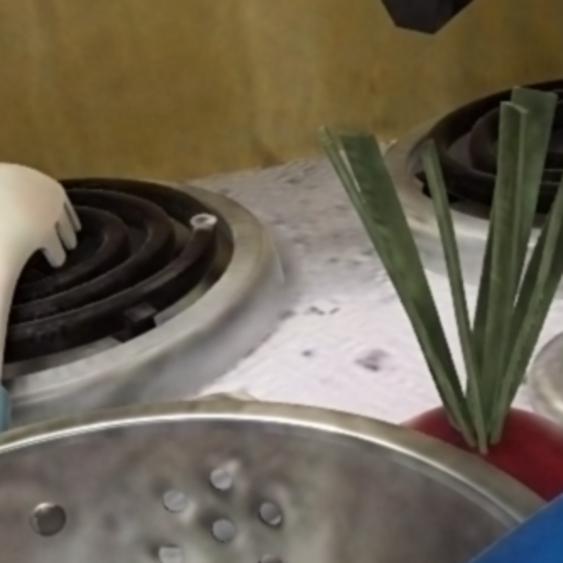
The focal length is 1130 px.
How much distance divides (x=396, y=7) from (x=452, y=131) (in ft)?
0.70

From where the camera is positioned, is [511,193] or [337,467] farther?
[511,193]

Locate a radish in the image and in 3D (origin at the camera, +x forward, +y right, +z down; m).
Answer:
[511,333], at (0.184, 0.038, 0.009)

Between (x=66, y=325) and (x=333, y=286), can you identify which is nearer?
(x=66, y=325)

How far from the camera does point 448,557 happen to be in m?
0.12

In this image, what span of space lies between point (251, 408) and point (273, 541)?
0.053 ft

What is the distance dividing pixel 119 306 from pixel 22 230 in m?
0.03

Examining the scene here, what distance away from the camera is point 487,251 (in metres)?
0.18

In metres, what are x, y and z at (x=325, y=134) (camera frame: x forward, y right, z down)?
(0.152, 0.006, -0.020)

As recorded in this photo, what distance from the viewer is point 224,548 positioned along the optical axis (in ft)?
0.44

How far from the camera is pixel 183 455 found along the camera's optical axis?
135 millimetres

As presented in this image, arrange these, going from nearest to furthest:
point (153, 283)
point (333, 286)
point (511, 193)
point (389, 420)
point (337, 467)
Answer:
point (337, 467), point (511, 193), point (389, 420), point (153, 283), point (333, 286)

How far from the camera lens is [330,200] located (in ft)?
1.12

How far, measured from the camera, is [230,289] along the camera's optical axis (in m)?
0.27

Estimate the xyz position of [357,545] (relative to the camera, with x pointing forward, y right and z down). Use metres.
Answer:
(0.127, 0.009, 0.030)

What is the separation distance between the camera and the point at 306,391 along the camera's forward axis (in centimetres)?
24.5

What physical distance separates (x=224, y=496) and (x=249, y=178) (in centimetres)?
24.1

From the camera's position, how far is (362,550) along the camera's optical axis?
127mm
